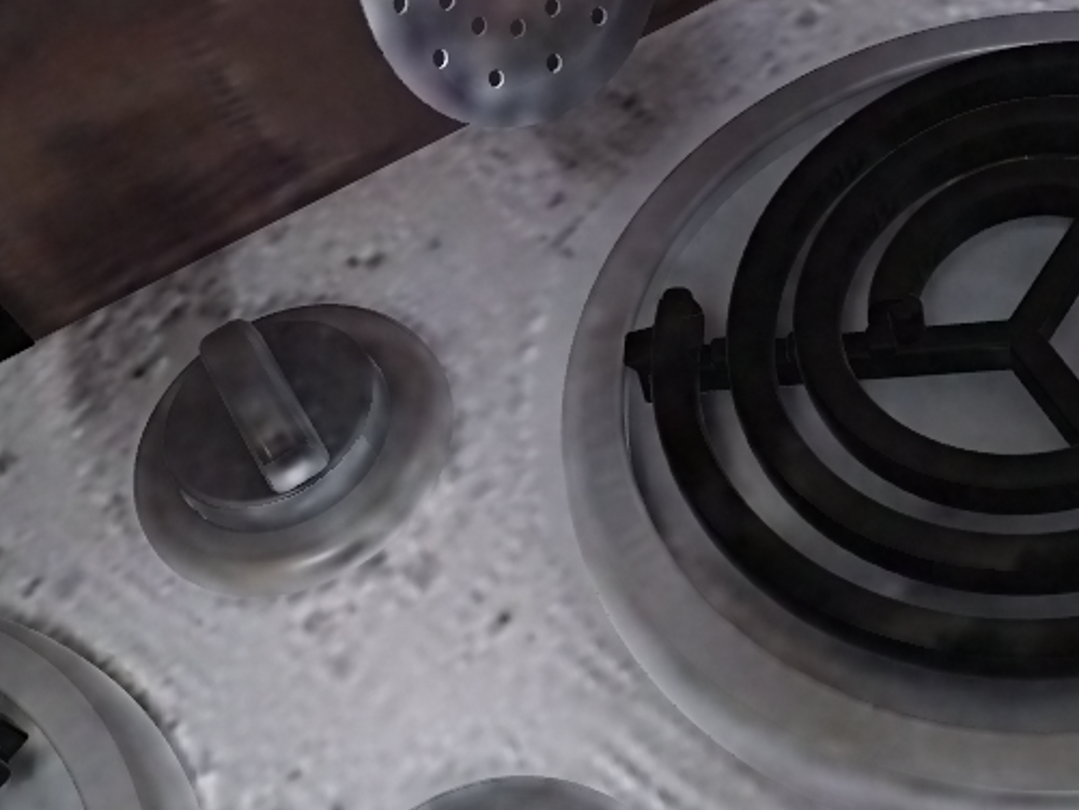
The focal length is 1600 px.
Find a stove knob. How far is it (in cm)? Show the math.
Position in the image: (278, 390)
Edges: (227, 527), (325, 323)
Size in the image = √((325 − 227)² + (527 − 323)²) = 226 px
Actual size ≈ 3.6 cm
Depth = focal length × actual size ÷ size in the image = 1600 × 3.6 ÷ 226 = 25.5 cm
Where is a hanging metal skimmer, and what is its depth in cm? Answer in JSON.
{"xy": [405, 48], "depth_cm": 19.1}
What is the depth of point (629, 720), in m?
0.218
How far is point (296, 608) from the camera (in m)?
0.243
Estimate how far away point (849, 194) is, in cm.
23.3
